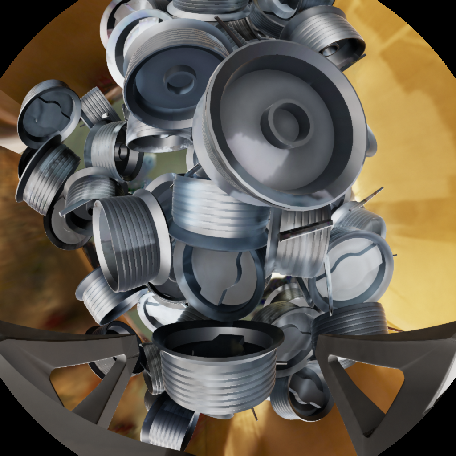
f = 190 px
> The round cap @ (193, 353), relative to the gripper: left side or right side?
Left.
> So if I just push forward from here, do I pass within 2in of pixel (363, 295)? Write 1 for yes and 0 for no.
0
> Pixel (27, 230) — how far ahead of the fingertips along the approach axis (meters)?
0.050m.
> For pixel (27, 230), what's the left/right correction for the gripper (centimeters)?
Left 24.6cm.
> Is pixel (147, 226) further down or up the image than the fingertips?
Up.
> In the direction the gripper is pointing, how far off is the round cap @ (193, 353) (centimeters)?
0.7cm.
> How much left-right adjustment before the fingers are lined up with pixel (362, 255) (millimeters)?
Right 107mm.
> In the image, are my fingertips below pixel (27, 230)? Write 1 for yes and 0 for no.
1.
